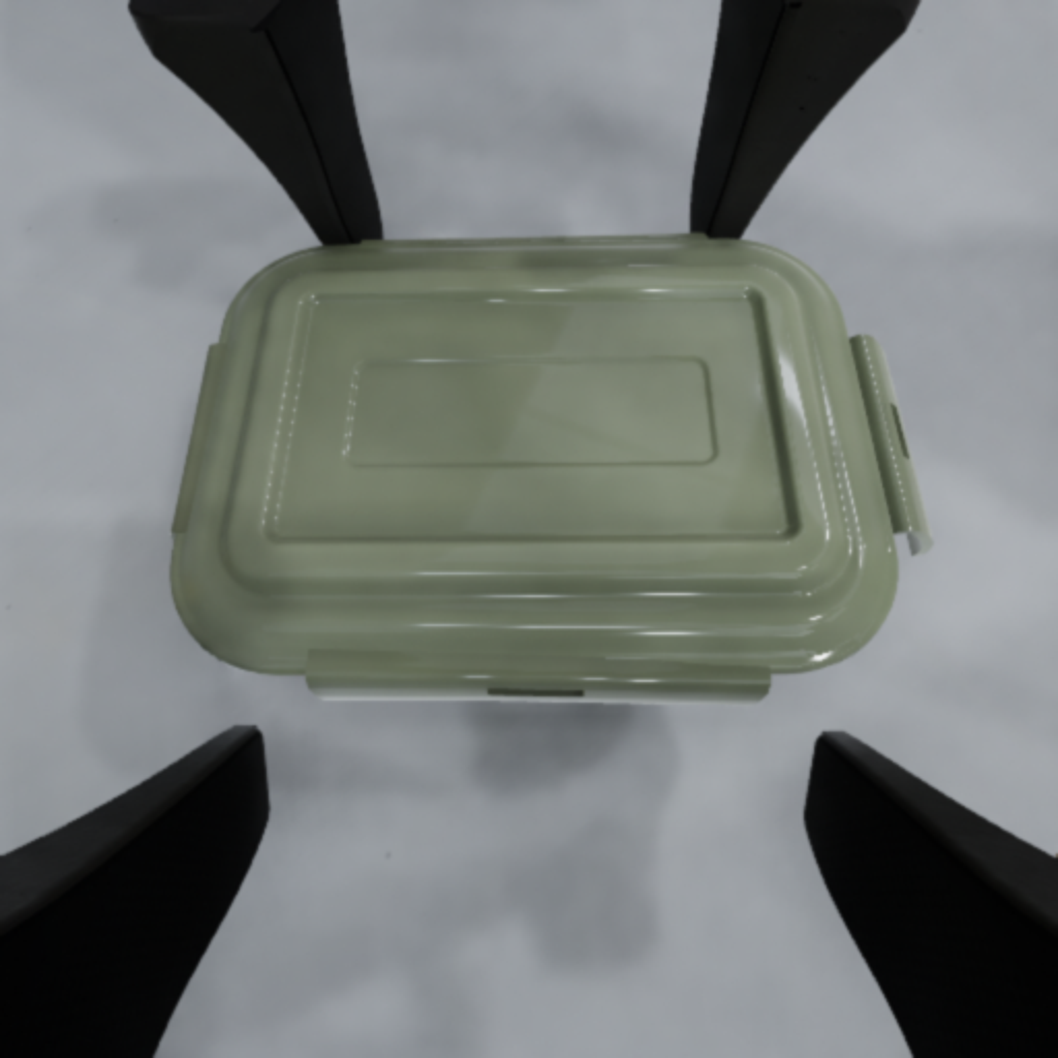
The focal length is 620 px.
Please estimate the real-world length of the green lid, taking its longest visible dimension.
14.7 centimeters
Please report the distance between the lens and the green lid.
12.6 centimeters
